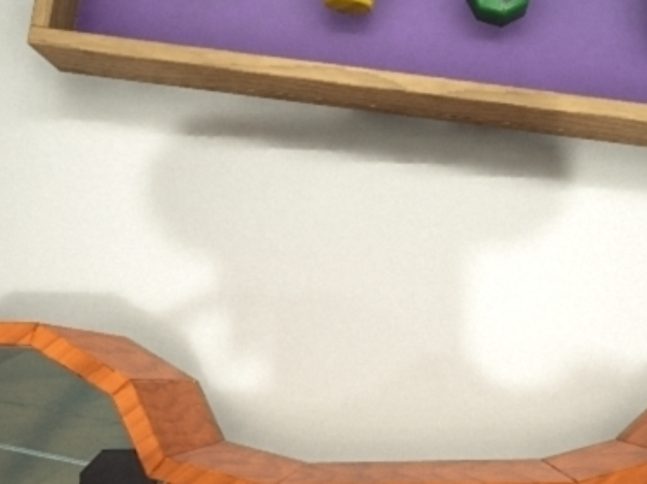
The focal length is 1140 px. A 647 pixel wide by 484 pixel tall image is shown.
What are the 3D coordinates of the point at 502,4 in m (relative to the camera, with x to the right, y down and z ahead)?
(0.039, -0.051, 0.243)

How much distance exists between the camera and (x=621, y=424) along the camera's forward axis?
9.64 inches

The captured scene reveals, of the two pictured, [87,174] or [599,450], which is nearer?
[599,450]

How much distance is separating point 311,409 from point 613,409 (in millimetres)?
66

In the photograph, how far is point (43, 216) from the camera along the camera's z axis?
0.262 metres

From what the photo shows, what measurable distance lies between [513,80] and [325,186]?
0.048 m

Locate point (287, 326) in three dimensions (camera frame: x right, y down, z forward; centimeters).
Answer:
(-0.8, 1.9, 25.4)

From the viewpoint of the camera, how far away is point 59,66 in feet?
0.852

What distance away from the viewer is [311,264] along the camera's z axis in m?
0.255

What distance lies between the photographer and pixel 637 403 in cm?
24.5

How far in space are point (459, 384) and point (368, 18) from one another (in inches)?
3.32

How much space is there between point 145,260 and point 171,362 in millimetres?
24

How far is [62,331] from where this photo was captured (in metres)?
0.203

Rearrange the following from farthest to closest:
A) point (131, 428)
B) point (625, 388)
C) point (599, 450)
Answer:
point (625, 388)
point (599, 450)
point (131, 428)

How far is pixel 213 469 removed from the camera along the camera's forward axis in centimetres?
19.2

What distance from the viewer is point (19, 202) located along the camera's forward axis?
0.263m

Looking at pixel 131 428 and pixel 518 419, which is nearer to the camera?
pixel 131 428

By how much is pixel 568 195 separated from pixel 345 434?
0.073 m

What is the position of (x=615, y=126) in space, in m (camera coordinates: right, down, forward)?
(0.062, -0.024, 0.237)

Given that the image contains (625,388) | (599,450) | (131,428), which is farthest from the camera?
(625,388)

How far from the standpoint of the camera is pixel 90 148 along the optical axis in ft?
0.863

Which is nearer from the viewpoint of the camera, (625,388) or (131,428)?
(131,428)

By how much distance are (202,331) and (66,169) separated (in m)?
0.049
